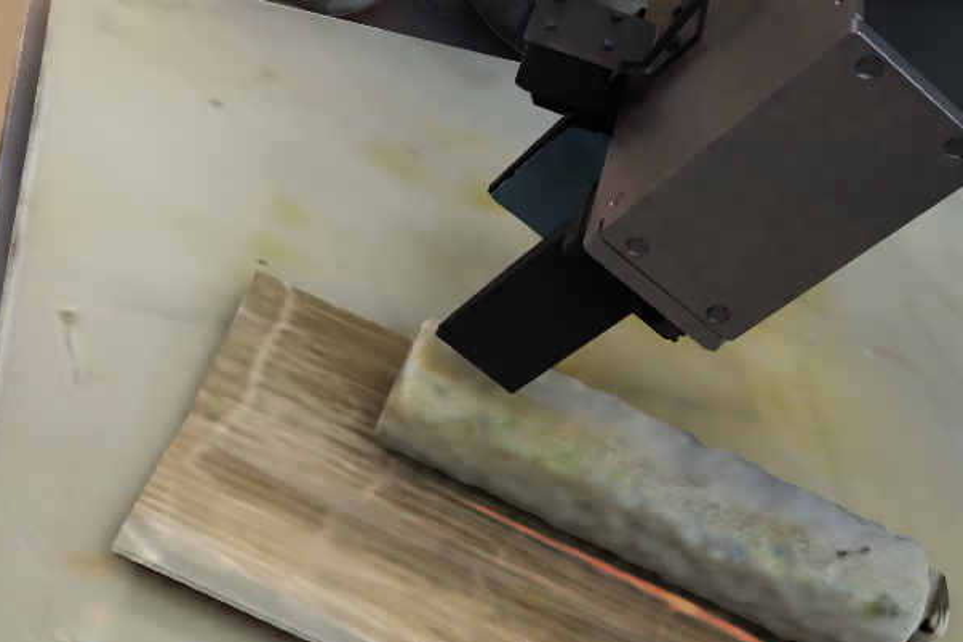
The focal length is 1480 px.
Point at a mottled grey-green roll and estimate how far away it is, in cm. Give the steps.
Position in the image: (752, 516)
Edges: (398, 375), (943, 633)
Apparent size = √((943 - 398)² + (633 - 375)²) = 603 px
Actual size ≈ 18.7 cm
Depth = focal length · actual size / apparent size = 1480 · 18.7 / 603 = 45.9 cm
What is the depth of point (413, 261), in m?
0.579
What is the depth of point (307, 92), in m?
0.637
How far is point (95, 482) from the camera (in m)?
0.458
